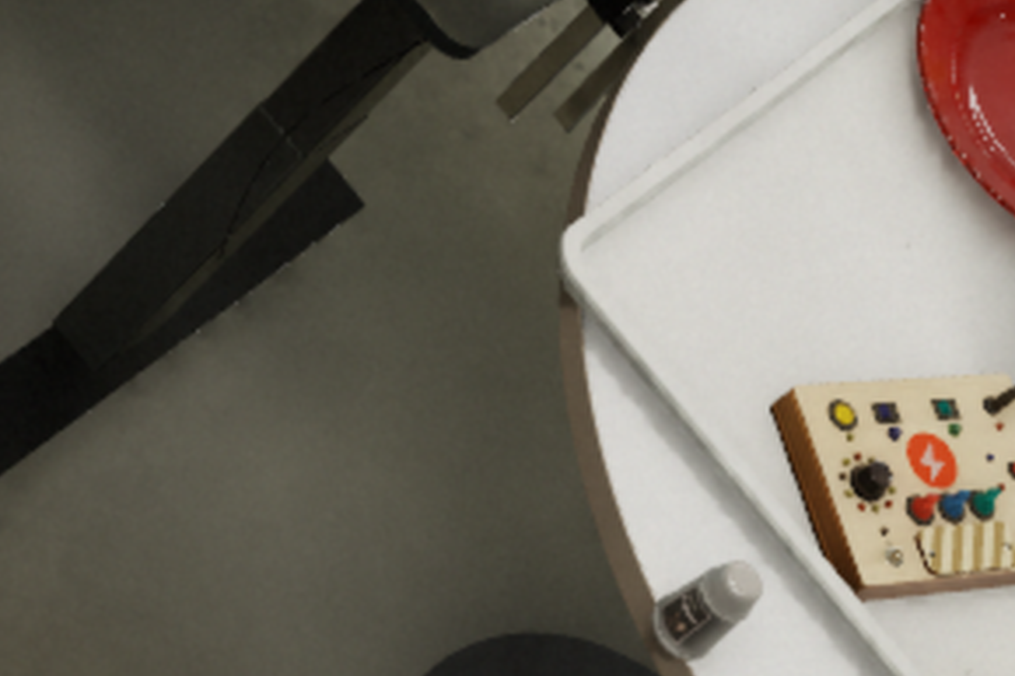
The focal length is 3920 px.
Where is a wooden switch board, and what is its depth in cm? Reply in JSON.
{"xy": [894, 457], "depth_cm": 257.0}
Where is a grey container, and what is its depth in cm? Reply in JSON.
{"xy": [698, 632], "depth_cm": 240.2}
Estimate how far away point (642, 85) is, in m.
2.651
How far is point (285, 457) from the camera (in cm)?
326.1
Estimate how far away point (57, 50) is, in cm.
333.0
